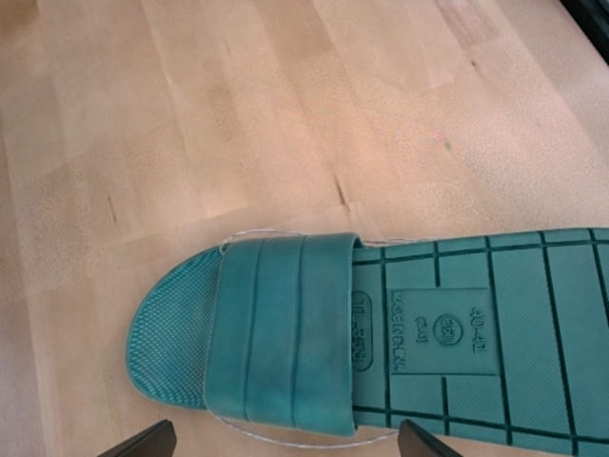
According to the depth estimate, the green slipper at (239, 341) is 6.1 inches from the camera.
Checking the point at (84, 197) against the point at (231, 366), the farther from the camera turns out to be the point at (84, 197).
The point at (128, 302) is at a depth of 8.7 inches.
